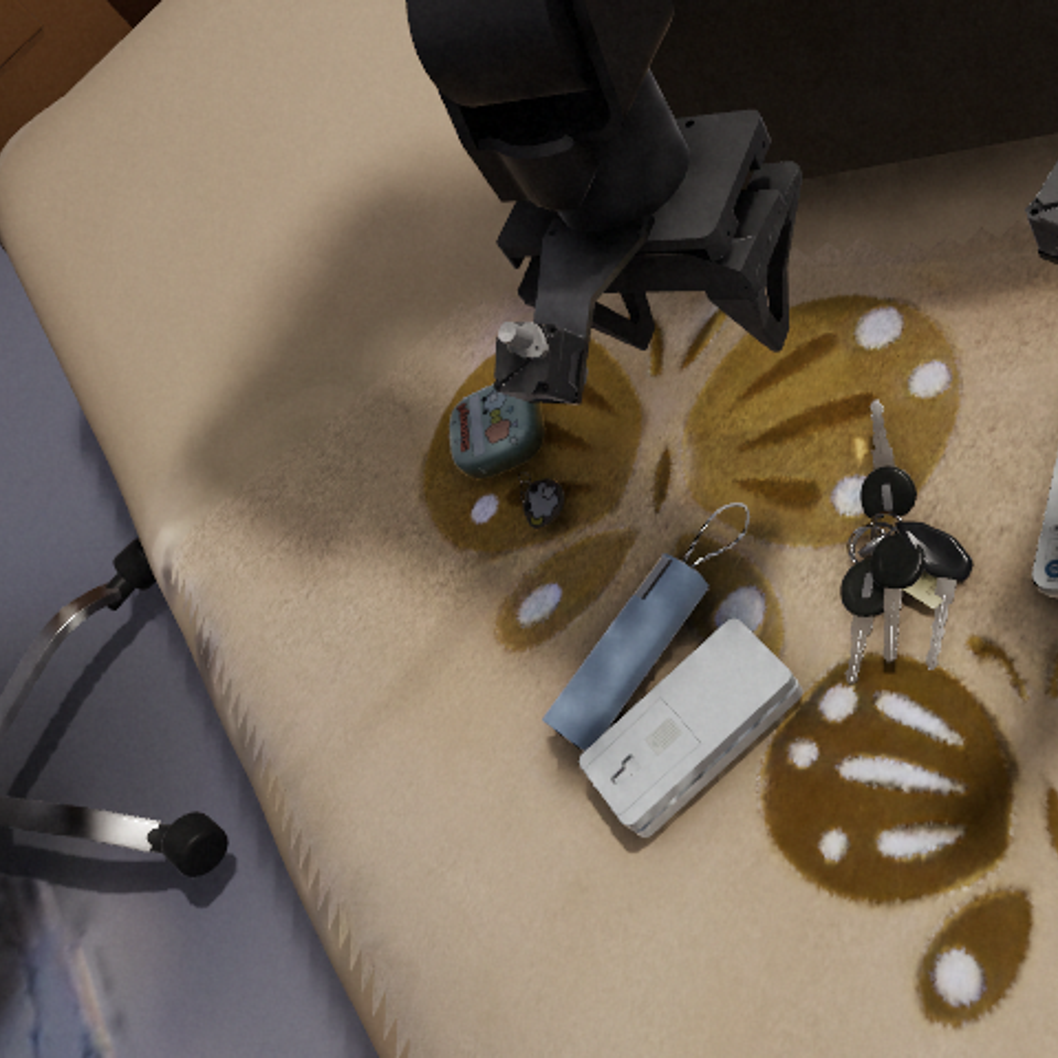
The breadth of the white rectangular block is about 5.3 cm.
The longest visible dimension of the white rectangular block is 10.8 cm.
